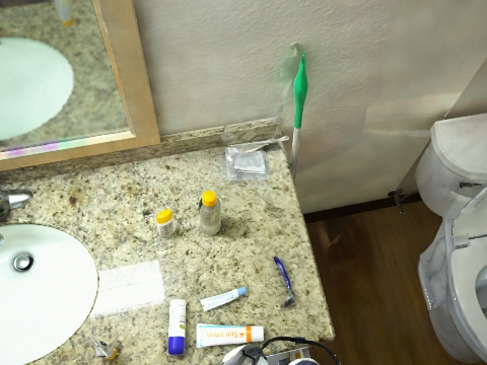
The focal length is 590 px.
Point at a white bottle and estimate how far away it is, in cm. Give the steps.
Position in the image: (180, 315)
Edges: (177, 299), (177, 335)
Size in the image = 335 − 299 = 36 px
True size ≈ 8.2 cm
Depth = focal length × true size / size in the image = 590 × 8.2 / 36 = 134.4 cm
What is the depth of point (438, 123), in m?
1.691
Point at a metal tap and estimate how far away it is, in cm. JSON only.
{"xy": [1, 209], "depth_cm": 143.2}
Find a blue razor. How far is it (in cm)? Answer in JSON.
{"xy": [284, 275], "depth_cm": 142.6}
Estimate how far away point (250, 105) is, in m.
1.451
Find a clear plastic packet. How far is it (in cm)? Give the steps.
Position in the image: (259, 170)
Edges: (226, 163), (266, 163)
Size in the image = 266 − 226 = 40 px
True size ≈ 10.6 cm
Depth = focal length × true size / size in the image = 590 × 10.6 / 40 = 156.3 cm
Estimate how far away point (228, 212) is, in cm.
149.7
